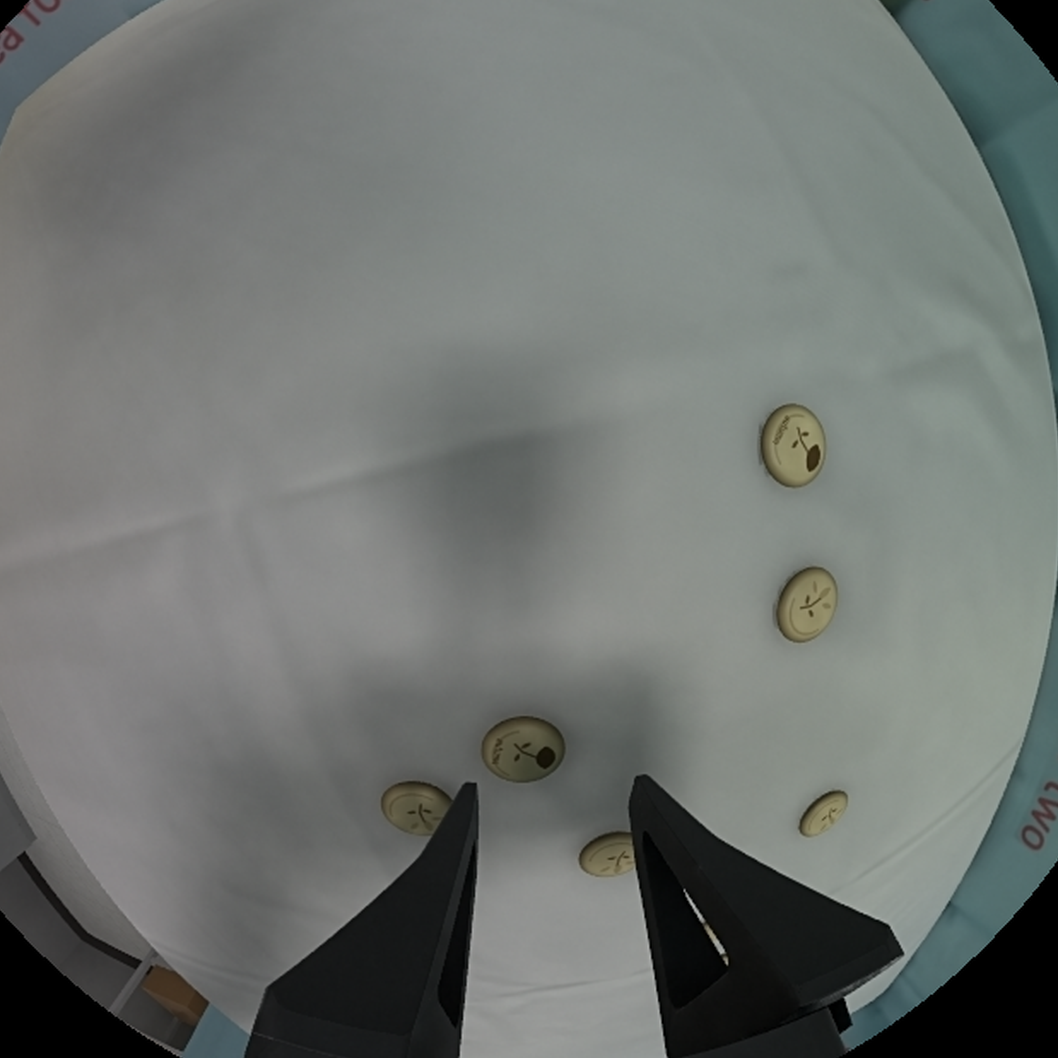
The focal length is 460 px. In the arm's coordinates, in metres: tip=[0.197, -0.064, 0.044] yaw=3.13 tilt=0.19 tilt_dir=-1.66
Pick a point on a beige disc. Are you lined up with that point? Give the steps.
Beige disc: at (523, 754)
Spot straight below the gripper: (548, 751)
Gap right in the image ≈ -0.007 m
Gap up in the image ≈ 0.000 m
Image right, in the arm's axes = (cos(yaw), sin(yaw)) = (cos(3.13), sin(3.13)) = (-1.000, 0.012)
Image up, in the arm's axes = (-sin(yaw), cos(yaw)) = (-0.012, -1.000)
Move = gap right * image right + gap up * image up = -0.007 * (-1.000, 0.012) + 0.000 * (-0.012, -1.000) = (0.007, 0.000) m
Goal = tip + move = (0.197, -0.064) + (0.007, 0.000) = (0.204, -0.064) m
Distance to move = sqrt(0.007^2 + 0.000^2) = 0.007 m
Lined up (within 0.02 m)? 0.007 < 0.02, so yes
